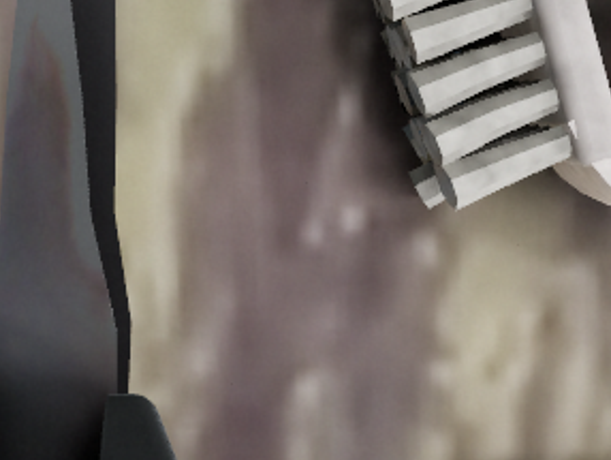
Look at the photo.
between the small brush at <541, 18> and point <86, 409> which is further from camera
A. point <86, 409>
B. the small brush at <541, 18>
B.
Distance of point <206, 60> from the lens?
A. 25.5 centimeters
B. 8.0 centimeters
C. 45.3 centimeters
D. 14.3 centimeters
D.
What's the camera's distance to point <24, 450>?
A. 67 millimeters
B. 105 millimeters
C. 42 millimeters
B.
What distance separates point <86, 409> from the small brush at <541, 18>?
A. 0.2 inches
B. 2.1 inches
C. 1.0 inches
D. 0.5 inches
B.
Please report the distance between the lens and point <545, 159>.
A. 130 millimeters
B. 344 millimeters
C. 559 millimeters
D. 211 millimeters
A.
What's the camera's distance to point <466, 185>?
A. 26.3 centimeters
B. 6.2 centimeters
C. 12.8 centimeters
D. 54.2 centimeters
C.
